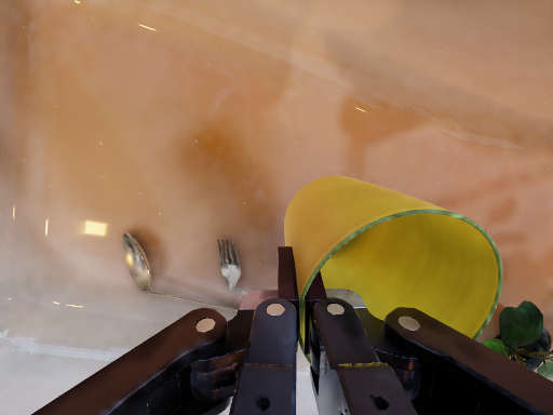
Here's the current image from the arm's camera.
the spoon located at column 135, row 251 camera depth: 288 millimetres
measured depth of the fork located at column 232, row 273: 305 millimetres
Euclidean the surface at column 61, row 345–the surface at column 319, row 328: 333 millimetres
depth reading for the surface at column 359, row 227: 88 millimetres
